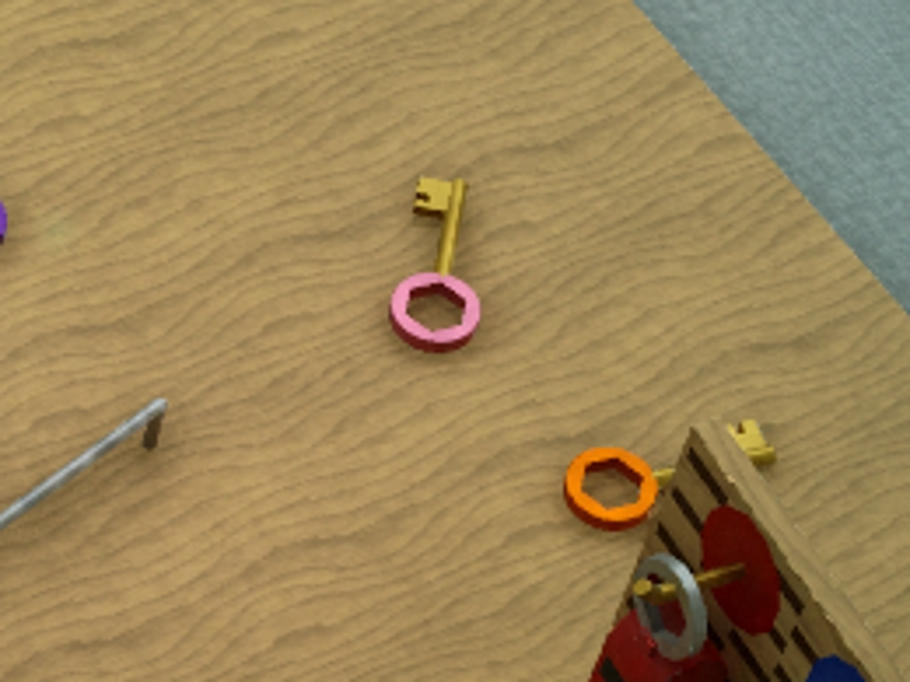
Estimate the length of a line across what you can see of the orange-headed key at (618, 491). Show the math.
Actual span ≈ 2.2 cm
Edge pixels: (567, 474), (654, 503)
Apparent span = √((654 − 567)² + (503 − 474)²) = 92 px
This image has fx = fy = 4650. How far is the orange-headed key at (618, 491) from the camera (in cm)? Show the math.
Depth = focal length × actual span / apparent span = 4650 × 2.2 / 92 = 111.2 cm
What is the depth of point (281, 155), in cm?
115.5
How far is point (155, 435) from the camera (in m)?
1.092
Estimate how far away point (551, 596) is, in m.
1.082
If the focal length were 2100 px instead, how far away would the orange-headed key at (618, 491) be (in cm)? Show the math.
Depth = focal length × actual span / apparent span = 2100 × 2.2 / 92 = 50.2 cm
